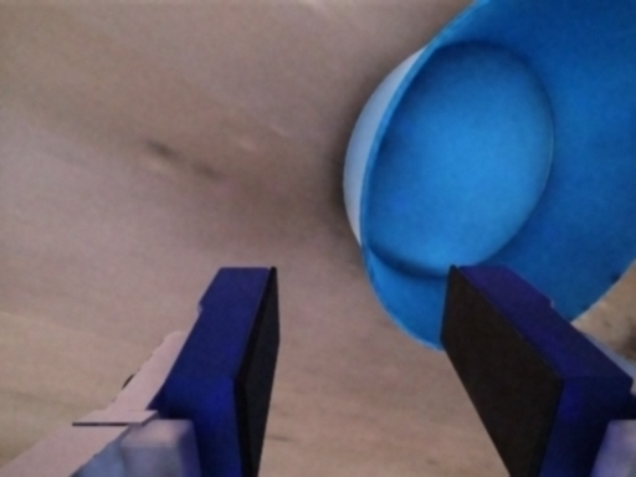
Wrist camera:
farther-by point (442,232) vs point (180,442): 11.8cm
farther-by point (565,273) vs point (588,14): 4.0cm
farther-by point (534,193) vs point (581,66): 3.7cm
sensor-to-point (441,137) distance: 14.1cm
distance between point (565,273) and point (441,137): 7.6cm
